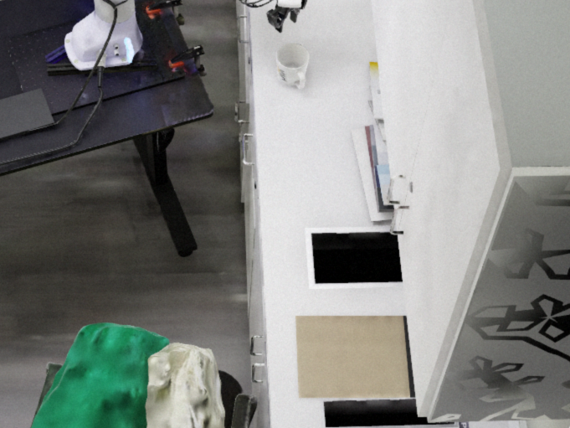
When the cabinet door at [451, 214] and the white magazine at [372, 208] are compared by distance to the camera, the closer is the cabinet door.
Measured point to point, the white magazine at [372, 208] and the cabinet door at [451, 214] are 1.22 m apart.
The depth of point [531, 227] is 2.12 m.
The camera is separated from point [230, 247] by 4.52 m.
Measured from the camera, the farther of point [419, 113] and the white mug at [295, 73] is the white mug at [295, 73].
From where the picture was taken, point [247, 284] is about 4.31 m away.
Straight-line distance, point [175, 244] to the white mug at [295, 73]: 0.92 m.
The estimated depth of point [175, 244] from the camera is 4.42 m.
